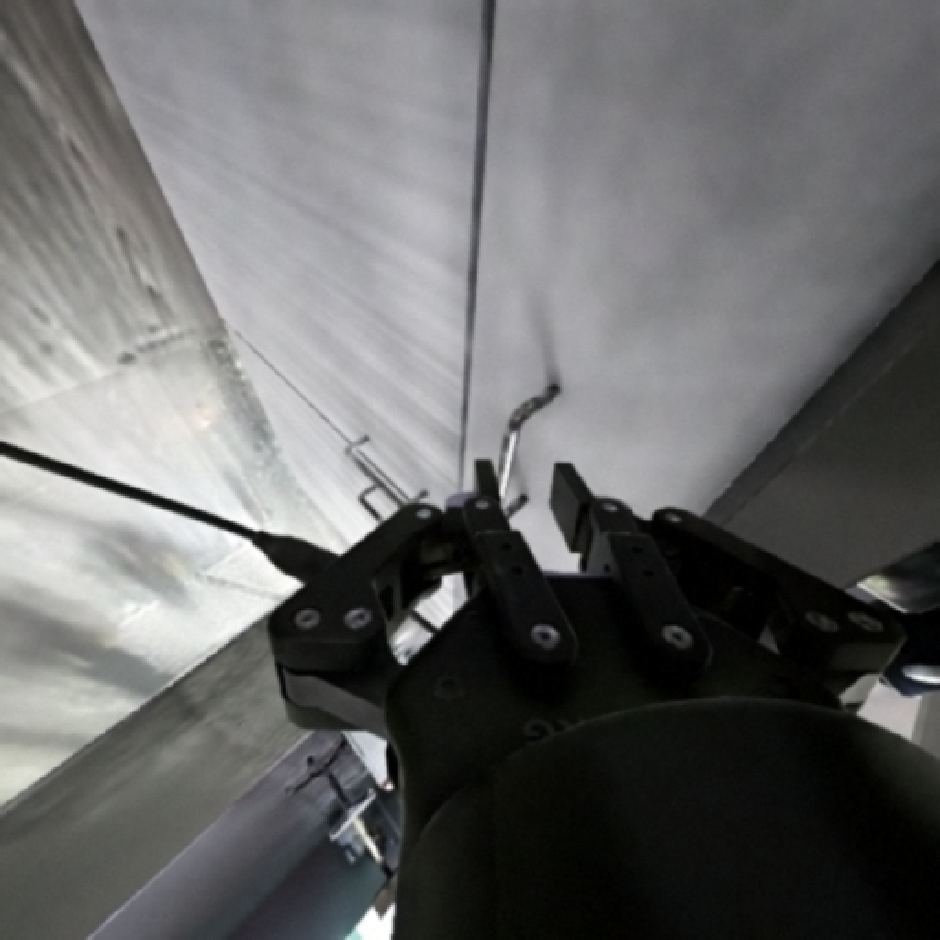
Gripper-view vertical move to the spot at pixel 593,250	up
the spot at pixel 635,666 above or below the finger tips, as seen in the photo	below
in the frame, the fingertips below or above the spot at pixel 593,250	below
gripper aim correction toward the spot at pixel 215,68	left by 0.187 meters / up by 0.212 meters
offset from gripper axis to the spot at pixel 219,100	left by 0.195 meters / up by 0.201 meters
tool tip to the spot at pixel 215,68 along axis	0.210 meters
